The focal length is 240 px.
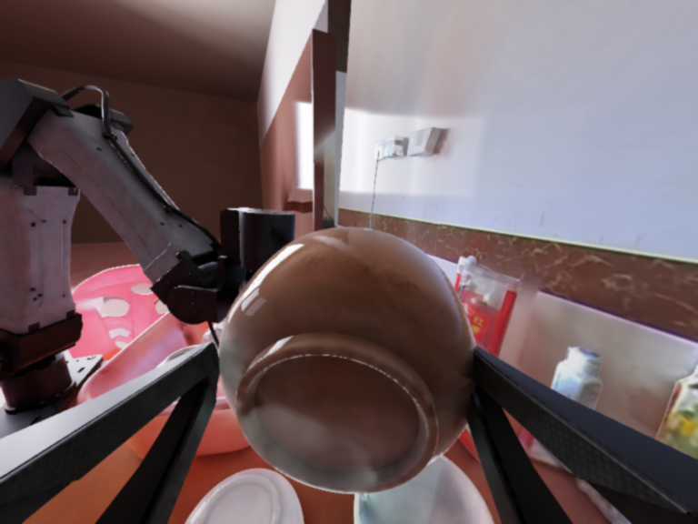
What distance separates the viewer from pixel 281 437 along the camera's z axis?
92 millimetres

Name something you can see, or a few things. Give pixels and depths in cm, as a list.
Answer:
- white wall socket [391, 146]: 79.5 cm
- bowl [304, 380]: 8.1 cm

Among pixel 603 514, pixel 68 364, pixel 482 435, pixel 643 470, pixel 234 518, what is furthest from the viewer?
pixel 68 364

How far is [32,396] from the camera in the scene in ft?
1.142

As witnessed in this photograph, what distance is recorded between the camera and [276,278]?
8.3 cm

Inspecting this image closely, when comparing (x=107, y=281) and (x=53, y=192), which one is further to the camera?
(x=107, y=281)

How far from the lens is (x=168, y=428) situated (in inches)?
2.98

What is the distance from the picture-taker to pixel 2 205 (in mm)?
267

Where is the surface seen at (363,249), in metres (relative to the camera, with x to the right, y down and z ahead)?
(0.005, -0.004, 0.088)

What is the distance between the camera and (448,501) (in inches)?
9.49

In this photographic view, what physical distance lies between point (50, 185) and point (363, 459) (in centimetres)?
43.7

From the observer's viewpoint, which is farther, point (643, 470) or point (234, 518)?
point (234, 518)

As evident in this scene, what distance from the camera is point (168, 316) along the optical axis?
43.7 cm

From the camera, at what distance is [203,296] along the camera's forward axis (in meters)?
0.247

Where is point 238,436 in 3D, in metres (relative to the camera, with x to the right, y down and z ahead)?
(-0.136, 0.214, 0.301)

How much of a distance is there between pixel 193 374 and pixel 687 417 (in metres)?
0.500

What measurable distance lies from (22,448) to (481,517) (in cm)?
30.4

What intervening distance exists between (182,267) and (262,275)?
0.211 meters
